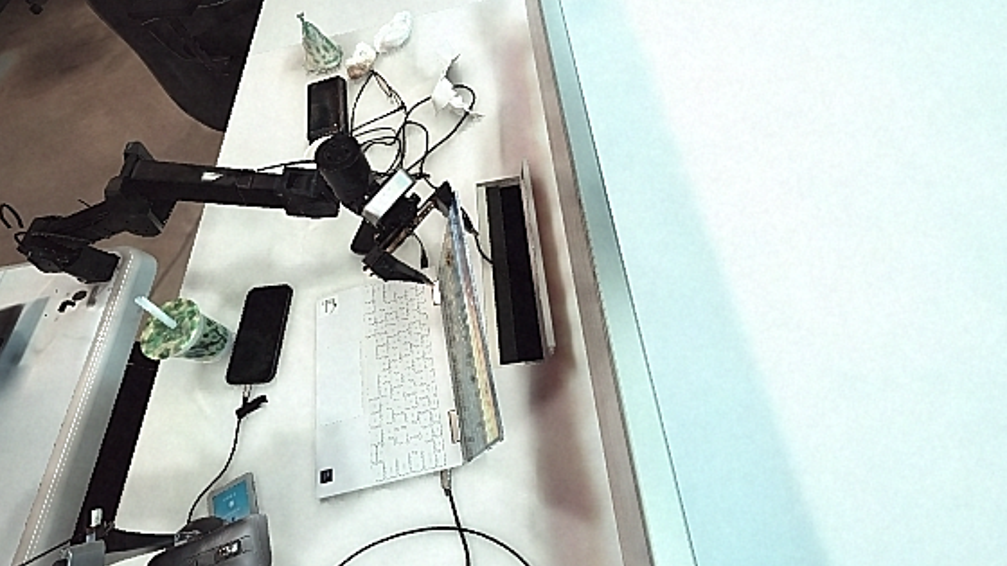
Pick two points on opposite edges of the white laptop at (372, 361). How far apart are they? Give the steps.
Real span ≈ 29.4 cm
Endpoints: (362, 285), (390, 481)
Apparent span = √((390 - 362)² + (481 - 285)²) = 198 px
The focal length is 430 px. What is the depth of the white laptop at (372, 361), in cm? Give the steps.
Depth = focal length · real span / apparent span = 430 · 29.4 / 198 = 63.8 cm
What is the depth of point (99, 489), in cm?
96.2
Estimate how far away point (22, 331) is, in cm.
80.0
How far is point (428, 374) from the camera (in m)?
0.618
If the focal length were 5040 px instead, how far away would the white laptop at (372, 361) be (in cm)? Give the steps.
Depth = focal length · real span / apparent span = 5040 · 29.4 / 198 = 748.4 cm
